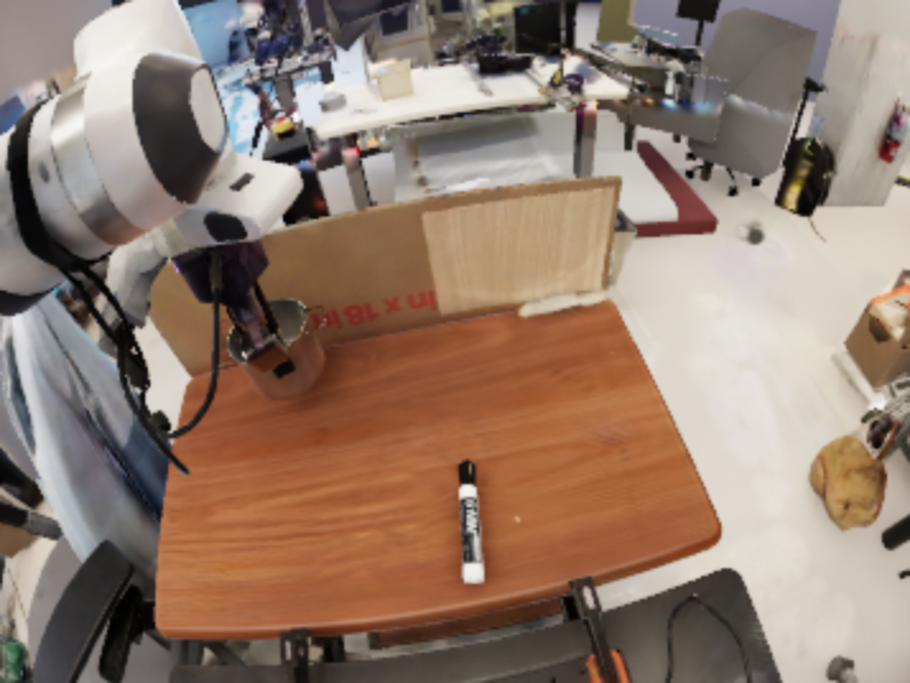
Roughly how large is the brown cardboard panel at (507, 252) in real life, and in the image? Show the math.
Actual span ≈ 21.3 cm
Endpoints: (431, 263), (606, 238)
Apparent span = √((606 − 431)² + (263 − 238)²) = 177 px
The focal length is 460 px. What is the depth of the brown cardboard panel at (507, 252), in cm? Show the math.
Depth = focal length × actual span / apparent span = 460 × 21.3 / 177 = 55.4 cm
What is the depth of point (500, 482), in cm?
43.9
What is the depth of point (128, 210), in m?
0.152
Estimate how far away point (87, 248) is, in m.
0.154
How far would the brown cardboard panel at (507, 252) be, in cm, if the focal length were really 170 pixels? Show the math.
Depth = focal length × actual span / apparent span = 170 × 21.3 / 177 = 20.5 cm
